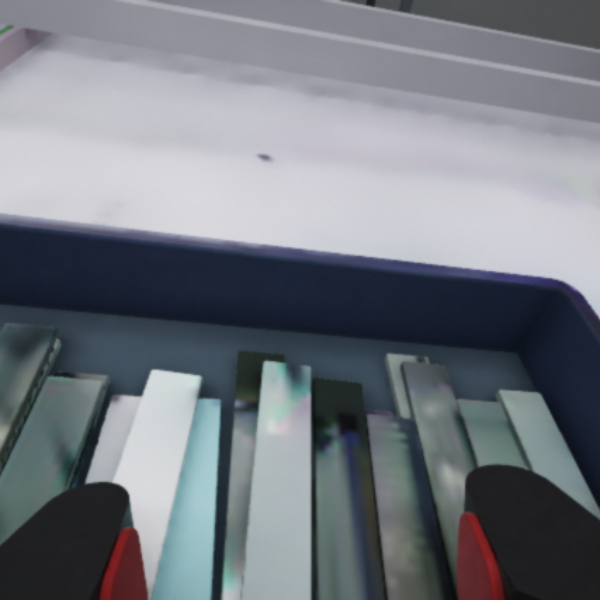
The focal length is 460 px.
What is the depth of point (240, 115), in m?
0.48
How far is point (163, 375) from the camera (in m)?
0.22
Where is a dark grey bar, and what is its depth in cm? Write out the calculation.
Position in the image: (391, 470)
Edge pixels: (376, 514), (434, 508)
Size in the image = sqrt((434 - 376)^2 + (514 - 508)^2) = 58 px
Real size ≈ 2.5 cm
Distance = focal length * real size / size in the image = 460 * 2.5 / 58 = 19.8 cm
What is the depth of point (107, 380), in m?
0.22
